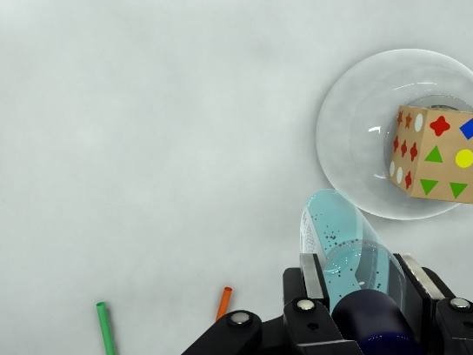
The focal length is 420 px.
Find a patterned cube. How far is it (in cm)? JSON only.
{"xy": [423, 146], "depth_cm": 24.4}
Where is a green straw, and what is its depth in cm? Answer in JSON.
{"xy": [105, 330], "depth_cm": 40.8}
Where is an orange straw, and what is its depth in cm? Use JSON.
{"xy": [225, 298], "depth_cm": 40.3}
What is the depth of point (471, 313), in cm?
11.4
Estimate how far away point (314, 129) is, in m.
0.38
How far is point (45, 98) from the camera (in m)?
0.37
